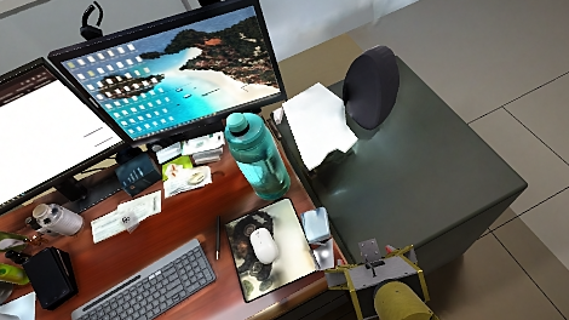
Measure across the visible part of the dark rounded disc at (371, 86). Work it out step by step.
Real size ~ 19.5 cm
Endpoints: (344, 80), (396, 92)
Size in the image = sqrt((396 - 344)**2 + (92 - 80)**2) = 53 px
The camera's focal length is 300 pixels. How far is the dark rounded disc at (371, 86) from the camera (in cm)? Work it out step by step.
Distance = focal length * real size / size in the image = 300 * 19.5 / 53 = 110.4 cm
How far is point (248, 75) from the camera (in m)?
0.881
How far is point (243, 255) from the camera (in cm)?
83.0
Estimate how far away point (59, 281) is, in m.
0.820
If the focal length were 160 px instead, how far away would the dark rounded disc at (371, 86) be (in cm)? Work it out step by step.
Distance = focal length * real size / size in the image = 160 * 19.5 / 53 = 58.9 cm
